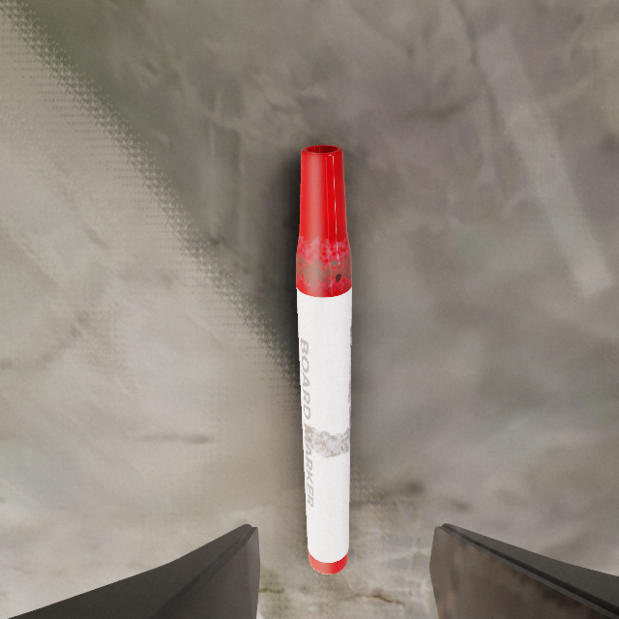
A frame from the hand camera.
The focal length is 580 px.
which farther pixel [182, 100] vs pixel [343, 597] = pixel [343, 597]
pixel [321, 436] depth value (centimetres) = 16.1
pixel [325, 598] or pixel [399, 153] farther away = pixel [325, 598]
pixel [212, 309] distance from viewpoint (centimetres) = 15.8
